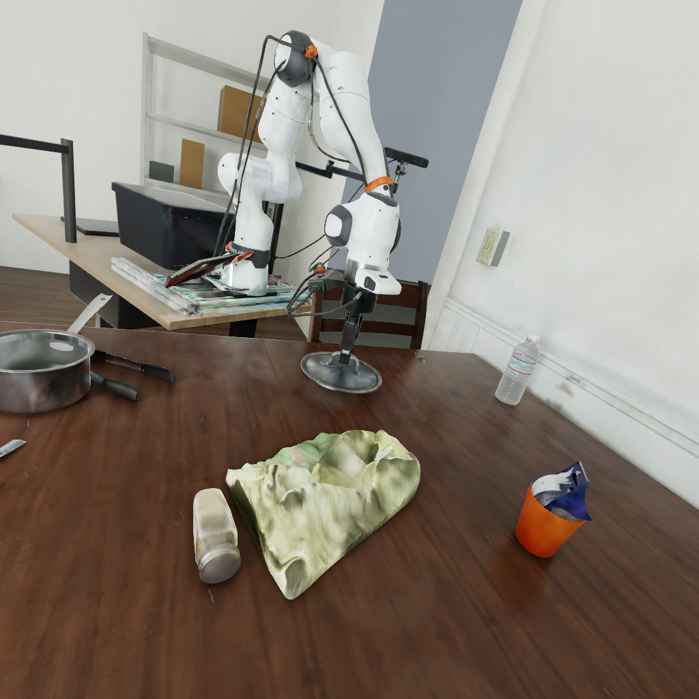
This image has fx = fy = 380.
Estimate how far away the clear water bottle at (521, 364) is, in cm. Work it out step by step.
Real size ≈ 17.0 cm
Endpoints: (505, 402), (531, 342)
Size in pixels = √((531 − 505)² + (402 − 342)²) = 65 px
Depth = focal length × real size / size in pixels = 380 × 17.0 / 65 = 99.4 cm
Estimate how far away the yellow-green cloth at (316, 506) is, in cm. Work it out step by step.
Real size ≈ 25.6 cm
Endpoints: (253, 537), (416, 457)
Size in pixels = √((416 − 253)² + (537 − 457)²) = 182 px
Depth = focal length × real size / size in pixels = 380 × 25.6 / 182 = 53.5 cm
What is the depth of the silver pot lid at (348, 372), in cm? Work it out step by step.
Real size ≈ 19.2 cm
Endpoints: (301, 361), (382, 381)
Size in pixels = √((382 − 301)² + (381 − 361)²) = 83 px
Depth = focal length × real size / size in pixels = 380 × 19.2 / 83 = 87.9 cm
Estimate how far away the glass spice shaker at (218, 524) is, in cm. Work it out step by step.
Real size ≈ 4.8 cm
Endpoints: (193, 527), (234, 523)
Size in pixels = √((234 − 193)² + (527 − 523)²) = 41 px
Depth = focal length × real size / size in pixels = 380 × 4.8 / 41 = 44.5 cm
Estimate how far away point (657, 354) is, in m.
0.856
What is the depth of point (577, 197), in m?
1.055
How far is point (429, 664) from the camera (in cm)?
38.2
